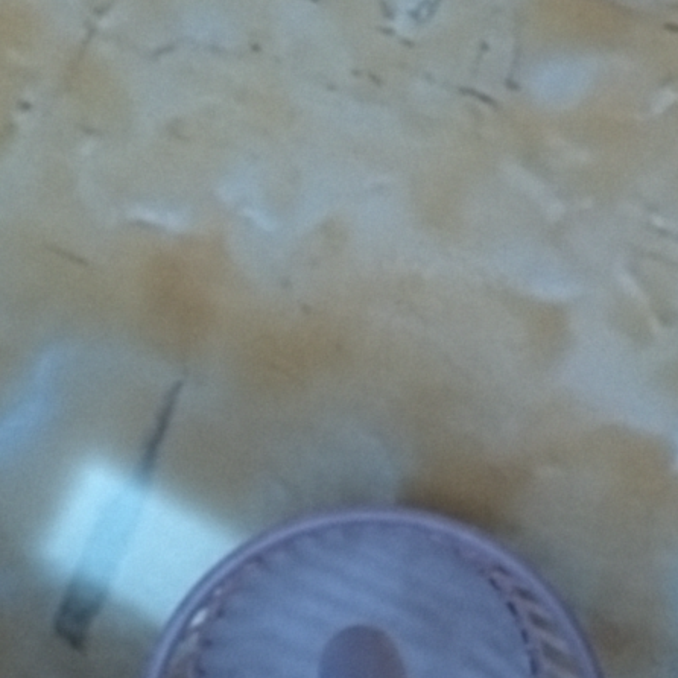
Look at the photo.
What's the distance to the pink ribbed holder @ (x=262, y=592) from the camera position? In cm, please. Round it.

39 centimetres

In this picture, how far from the camera is point (x=61, y=209)? In cm, please. Round it.

40 centimetres

Determine whether point (x=84, y=402) is located at a distance greater than 27 centimetres from the camera. Answer yes or no.

Yes

